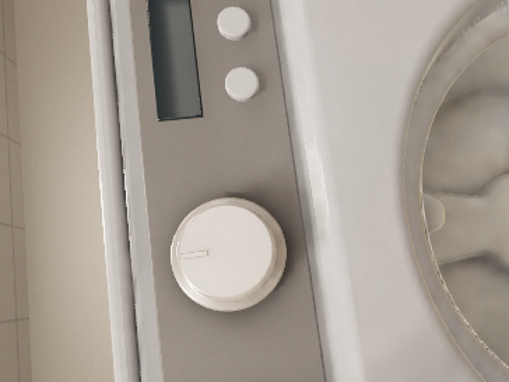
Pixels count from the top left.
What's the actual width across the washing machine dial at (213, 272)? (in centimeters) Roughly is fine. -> 5cm
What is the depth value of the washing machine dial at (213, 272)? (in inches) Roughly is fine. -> 7in
